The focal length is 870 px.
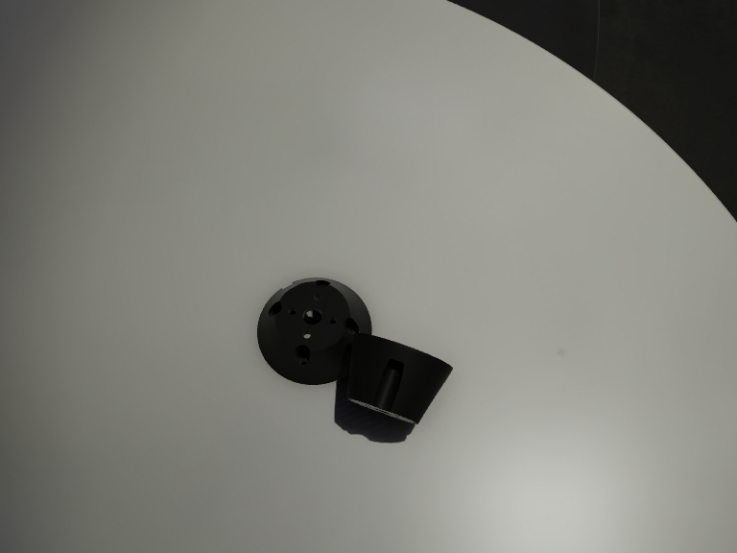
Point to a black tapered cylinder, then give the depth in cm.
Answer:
(382, 369), 49.7 cm

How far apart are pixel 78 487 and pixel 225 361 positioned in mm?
115

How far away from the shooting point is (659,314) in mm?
569

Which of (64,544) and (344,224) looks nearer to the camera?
(64,544)

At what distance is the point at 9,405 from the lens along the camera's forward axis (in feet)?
1.780

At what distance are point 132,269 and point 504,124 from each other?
0.919ft

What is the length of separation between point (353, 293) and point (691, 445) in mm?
229

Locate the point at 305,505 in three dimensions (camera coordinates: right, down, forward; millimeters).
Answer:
(-37, 136, 517)

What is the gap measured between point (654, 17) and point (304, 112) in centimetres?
164.7

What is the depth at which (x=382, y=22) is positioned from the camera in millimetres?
669

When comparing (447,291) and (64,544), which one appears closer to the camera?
(64,544)

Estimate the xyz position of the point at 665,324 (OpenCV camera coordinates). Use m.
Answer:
(0.192, 0.031, 0.566)

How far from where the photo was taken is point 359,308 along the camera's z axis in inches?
21.94

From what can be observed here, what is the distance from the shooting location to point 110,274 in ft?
1.904

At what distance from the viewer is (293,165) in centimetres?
61.6

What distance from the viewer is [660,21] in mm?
2032

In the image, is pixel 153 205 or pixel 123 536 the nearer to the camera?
pixel 123 536

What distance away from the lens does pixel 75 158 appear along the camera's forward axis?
24.32 inches
